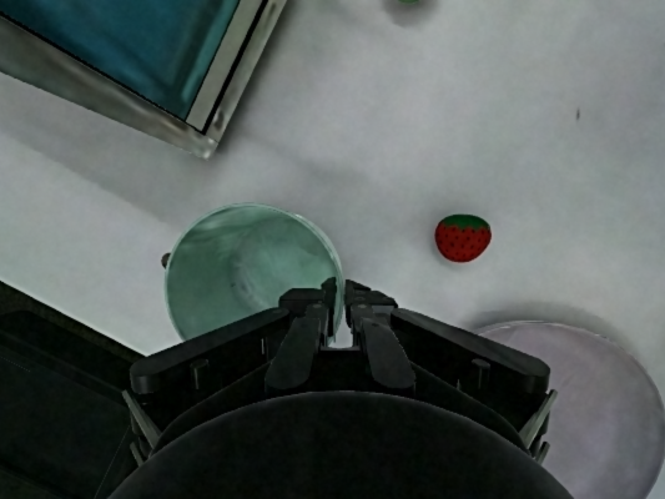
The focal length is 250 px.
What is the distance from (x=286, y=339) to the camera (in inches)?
3.03

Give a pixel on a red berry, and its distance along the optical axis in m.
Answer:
(456, 240), 0.201 m

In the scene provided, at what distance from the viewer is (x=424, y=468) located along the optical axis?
0.83 inches

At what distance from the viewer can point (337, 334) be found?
10.12 inches

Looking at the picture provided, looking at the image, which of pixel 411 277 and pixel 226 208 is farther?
pixel 411 277

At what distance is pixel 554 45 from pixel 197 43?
0.290 m

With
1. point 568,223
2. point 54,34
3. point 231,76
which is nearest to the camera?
point 54,34

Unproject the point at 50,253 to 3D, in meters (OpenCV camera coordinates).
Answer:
(-0.291, 0.005, 0.262)

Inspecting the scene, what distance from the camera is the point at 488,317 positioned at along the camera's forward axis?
0.806 feet

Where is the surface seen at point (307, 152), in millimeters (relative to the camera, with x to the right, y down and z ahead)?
(-23, -92, 234)

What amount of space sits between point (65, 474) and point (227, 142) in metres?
1.276

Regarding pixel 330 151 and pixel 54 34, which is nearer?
pixel 54 34

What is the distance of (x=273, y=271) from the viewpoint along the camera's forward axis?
246mm

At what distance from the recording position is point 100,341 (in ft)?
3.029

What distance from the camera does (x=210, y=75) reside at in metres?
0.176

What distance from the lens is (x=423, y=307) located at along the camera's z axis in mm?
248

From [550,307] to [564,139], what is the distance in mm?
162

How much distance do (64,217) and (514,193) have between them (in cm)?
44.6
